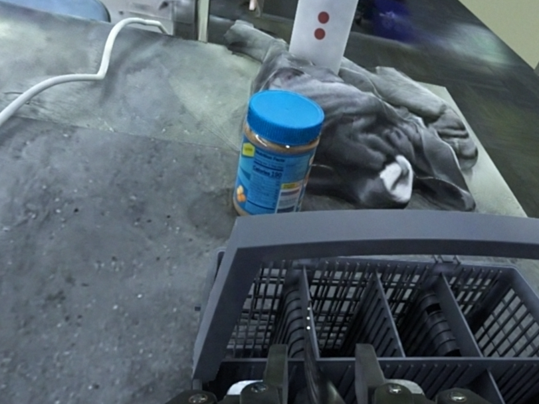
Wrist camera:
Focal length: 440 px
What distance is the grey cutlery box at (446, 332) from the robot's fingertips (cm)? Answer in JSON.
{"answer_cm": 13.5}
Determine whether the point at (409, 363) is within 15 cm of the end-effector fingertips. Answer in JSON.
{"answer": true}
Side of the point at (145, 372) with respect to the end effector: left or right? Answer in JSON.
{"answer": "left"}
